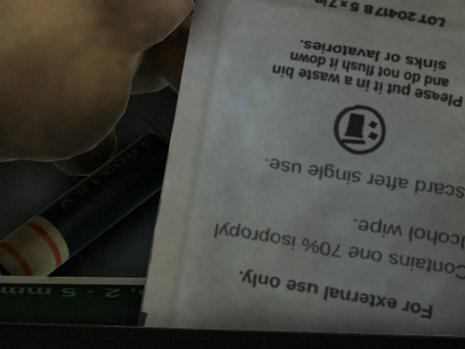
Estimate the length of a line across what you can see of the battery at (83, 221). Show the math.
True span ≈ 1.0 cm
Edge pixels: (63, 193), (96, 238)
Span in pixels = √((96 − 63)² + (238 − 193)²) = 56 px
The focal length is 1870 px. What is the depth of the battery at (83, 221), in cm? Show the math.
Depth = focal length × true span ÷ span in pixels = 1870 × 1.0 ÷ 56 = 33.4 cm
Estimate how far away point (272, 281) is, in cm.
31.3
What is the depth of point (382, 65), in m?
0.319
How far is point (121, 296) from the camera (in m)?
0.320
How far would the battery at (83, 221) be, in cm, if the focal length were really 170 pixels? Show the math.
Depth = focal length × true span ÷ span in pixels = 170 × 1.0 ÷ 56 = 3.0 cm
